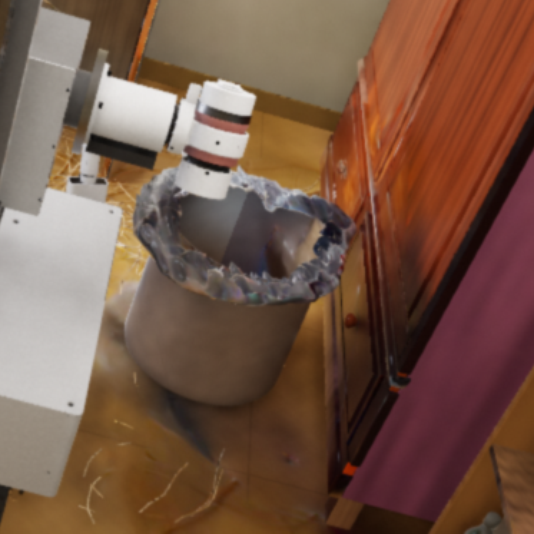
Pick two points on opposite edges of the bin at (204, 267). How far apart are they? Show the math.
Real span ≈ 49.2 cm
Edge pixels: (179, 394), (260, 177)
Span in the image = √((260 - 179)² + (394 - 177)²) = 232 px
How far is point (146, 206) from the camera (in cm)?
241.6
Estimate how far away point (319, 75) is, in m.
3.447
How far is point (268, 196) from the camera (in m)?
2.559
